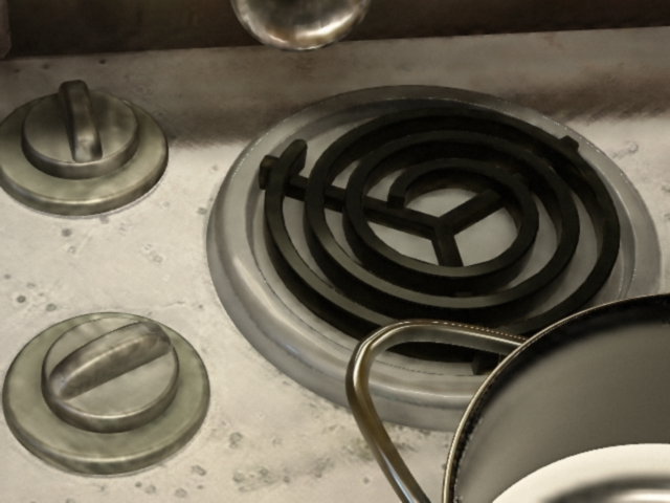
When point (182, 386) and point (275, 68) are compared by camera distance, the farther is point (275, 68).
Straight-line distance, point (54, 173) to the stove knob @ (58, 133): 0.013m.
Of point (598, 333) and the stove knob @ (58, 133), the camera is closer to point (598, 333).
